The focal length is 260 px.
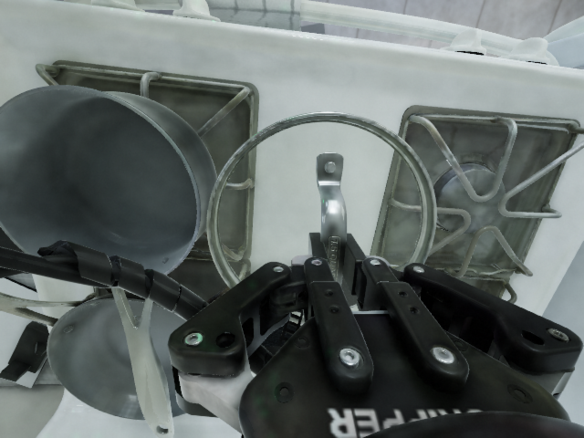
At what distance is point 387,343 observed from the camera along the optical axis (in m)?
0.08

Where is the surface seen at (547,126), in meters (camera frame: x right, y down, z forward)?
(0.312, -0.113, 0.319)

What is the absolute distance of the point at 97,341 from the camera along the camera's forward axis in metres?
0.36

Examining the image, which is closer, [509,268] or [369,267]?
[369,267]

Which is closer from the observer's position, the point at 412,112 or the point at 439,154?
the point at 412,112

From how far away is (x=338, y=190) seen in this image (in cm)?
16.4

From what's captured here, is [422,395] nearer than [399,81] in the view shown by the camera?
Yes

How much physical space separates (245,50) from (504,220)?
0.42m

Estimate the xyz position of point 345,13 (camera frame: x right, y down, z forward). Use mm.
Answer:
(76, -295, 374)

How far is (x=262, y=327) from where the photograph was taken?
0.377 ft

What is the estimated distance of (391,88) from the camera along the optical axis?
0.30m

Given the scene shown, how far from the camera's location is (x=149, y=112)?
0.668ft

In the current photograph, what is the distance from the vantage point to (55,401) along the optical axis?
63.8 cm

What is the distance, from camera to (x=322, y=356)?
77mm

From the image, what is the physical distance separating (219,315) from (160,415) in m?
0.26

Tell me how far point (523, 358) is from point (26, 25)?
1.460 feet

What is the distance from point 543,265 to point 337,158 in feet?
1.39
